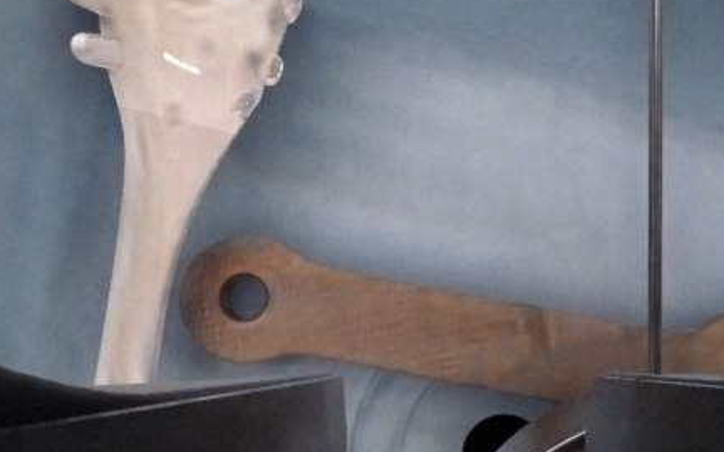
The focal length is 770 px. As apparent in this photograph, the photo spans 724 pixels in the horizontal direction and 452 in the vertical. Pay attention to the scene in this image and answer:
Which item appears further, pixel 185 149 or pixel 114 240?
pixel 114 240

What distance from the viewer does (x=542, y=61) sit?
15.6cm

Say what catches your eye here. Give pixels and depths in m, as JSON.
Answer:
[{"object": "brown wooden utensil", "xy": [305, 315], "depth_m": 0.154}, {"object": "white pasta spoon", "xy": [196, 35], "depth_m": 0.139}]

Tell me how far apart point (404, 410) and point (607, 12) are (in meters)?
0.09

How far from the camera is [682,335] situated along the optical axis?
0.15 metres

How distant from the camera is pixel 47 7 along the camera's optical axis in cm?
13.5

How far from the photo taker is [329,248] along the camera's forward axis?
16.4 centimetres

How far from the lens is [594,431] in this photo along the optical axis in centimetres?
9.2

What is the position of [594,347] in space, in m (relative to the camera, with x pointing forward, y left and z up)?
(0.150, -0.046, -0.024)

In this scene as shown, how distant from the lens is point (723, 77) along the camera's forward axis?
139mm

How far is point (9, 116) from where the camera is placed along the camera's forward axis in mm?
134

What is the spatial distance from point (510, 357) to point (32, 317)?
93 millimetres

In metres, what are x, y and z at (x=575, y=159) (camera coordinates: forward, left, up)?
(0.163, -0.046, 0.014)

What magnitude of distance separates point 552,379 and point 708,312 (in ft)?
0.12

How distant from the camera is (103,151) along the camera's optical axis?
0.524 feet

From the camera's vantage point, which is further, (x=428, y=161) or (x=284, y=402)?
(x=428, y=161)

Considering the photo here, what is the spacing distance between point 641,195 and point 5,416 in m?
0.15
